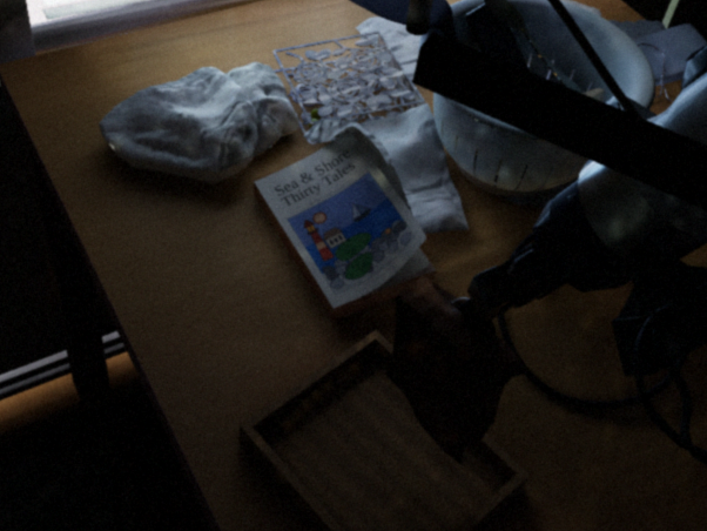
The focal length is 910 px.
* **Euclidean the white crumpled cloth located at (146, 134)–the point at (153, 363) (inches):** 11.4
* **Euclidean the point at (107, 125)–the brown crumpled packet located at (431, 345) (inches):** 19.9
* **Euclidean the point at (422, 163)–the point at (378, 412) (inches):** 13.6
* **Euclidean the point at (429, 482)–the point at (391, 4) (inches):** 21.0
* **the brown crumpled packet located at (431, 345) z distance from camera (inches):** 30.1
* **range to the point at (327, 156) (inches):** 41.0
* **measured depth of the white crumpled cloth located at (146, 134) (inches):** 41.0
